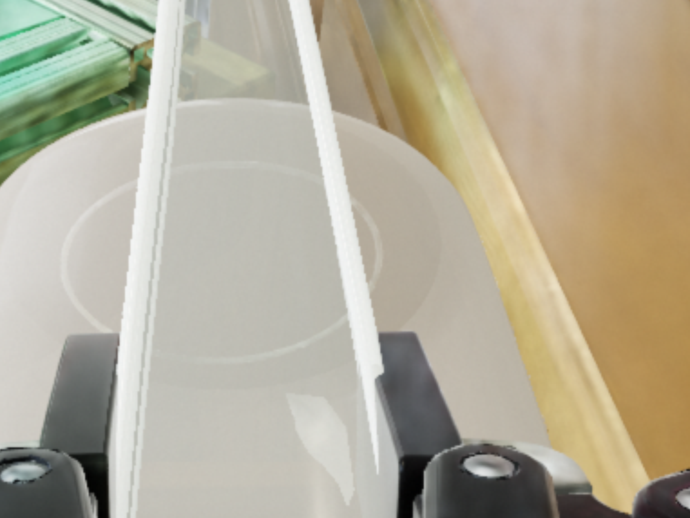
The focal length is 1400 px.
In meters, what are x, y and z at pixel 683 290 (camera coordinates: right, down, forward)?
(0.071, 0.007, 0.302)

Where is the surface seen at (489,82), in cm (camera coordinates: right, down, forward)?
(3.8, -4.6, 37.1)

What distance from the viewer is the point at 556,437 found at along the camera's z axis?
277mm

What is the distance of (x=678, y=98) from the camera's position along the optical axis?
375 mm

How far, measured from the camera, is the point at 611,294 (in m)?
0.298

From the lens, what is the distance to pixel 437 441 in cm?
14.4

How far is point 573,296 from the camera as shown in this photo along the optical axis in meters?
0.296

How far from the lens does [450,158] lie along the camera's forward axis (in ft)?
1.171

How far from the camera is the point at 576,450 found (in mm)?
268

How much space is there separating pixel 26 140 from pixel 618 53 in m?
0.217

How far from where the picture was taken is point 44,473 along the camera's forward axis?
12.7 centimetres

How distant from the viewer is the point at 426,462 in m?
0.140

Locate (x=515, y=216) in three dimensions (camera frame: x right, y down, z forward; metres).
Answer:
(0.038, -0.010, 0.320)
